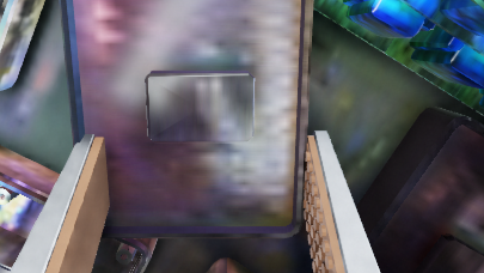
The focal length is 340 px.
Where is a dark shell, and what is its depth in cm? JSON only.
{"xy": [170, 74], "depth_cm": 10.0}
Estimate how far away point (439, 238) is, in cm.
12.2
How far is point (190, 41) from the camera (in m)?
0.102
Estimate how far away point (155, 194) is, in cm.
11.2
